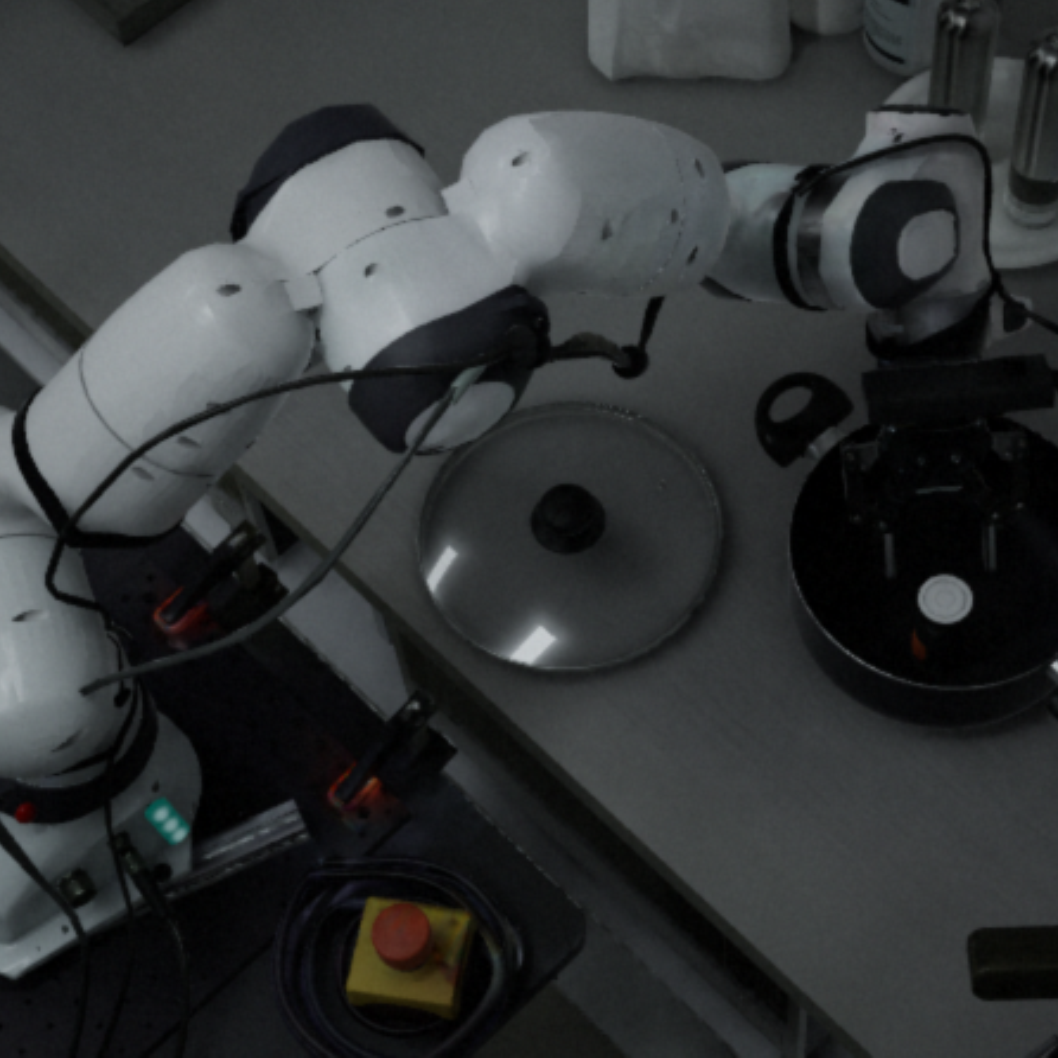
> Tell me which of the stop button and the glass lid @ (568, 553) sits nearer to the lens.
stop button
